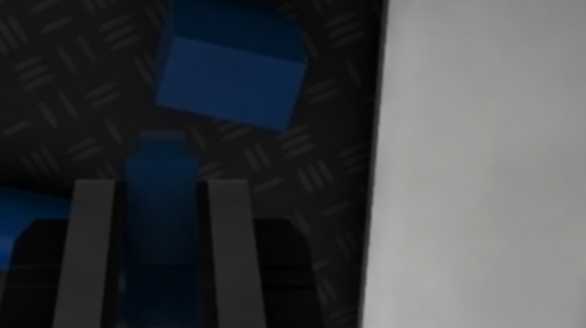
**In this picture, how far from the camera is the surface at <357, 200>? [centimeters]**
24.1 cm

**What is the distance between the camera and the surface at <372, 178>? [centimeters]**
23.4 cm

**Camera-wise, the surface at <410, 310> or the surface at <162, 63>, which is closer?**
The surface at <162, 63>

